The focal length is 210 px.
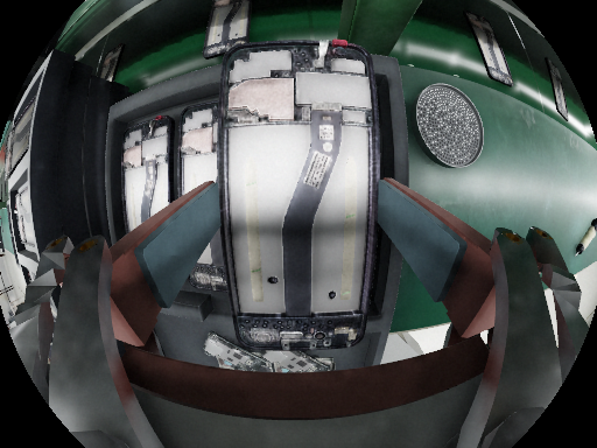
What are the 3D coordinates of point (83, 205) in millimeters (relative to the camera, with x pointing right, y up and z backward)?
(-253, 21, -158)

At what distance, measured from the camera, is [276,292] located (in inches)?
4.20

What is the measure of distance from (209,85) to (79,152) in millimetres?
191

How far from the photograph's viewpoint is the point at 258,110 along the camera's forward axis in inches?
3.36

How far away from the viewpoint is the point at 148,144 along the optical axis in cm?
16.1

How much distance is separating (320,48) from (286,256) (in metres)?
0.103

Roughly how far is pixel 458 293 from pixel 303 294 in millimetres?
76

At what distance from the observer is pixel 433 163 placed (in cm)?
23.3

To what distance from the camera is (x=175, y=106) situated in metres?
0.159

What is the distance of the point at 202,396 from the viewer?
0.57 inches

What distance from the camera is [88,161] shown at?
0.520 feet

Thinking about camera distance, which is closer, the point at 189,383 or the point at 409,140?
the point at 189,383

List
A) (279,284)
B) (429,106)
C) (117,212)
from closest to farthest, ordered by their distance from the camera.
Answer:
(279,284) < (117,212) < (429,106)

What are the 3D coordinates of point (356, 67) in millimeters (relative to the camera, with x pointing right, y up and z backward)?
(28, 76, -81)

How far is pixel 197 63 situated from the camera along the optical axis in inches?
9.57

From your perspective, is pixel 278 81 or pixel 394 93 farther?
pixel 394 93

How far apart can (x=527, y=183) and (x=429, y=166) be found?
0.773 feet

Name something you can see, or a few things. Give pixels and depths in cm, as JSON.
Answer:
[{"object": "round grey tray", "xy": [454, 146], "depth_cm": 21.3}]
